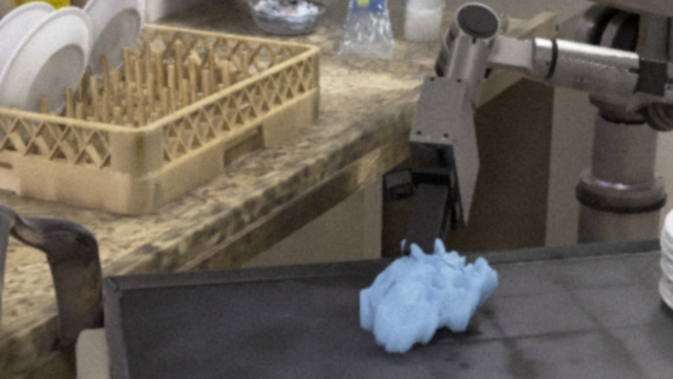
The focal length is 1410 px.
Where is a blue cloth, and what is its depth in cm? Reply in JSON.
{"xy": [400, 314], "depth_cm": 129.4}
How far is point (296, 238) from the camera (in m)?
3.059
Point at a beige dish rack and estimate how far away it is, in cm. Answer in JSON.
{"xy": [182, 116], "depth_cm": 175.1}
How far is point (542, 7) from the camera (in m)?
2.934
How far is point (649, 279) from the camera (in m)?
1.477
